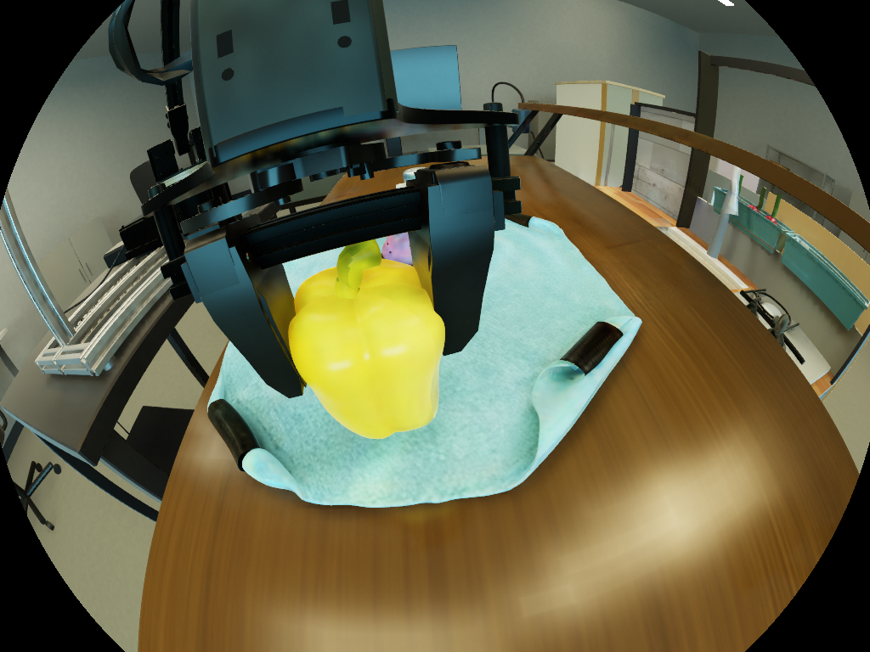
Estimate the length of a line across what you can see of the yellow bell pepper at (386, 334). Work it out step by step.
Actual span ≈ 3.8 cm
Endpoints: (303, 379), (434, 310)
Span in pixels = sqrt((434 - 303)^2 + (379 - 310)^2) = 148 px
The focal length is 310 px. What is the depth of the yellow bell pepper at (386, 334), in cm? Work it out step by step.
Depth = focal length * actual span / span in pixels = 310 * 3.8 / 148 = 8.0 cm
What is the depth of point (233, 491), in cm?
11.4
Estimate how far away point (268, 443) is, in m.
0.133
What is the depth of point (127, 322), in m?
0.179
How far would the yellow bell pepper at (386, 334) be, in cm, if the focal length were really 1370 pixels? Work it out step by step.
Depth = focal length * actual span / span in pixels = 1370 * 3.8 / 148 = 35.2 cm
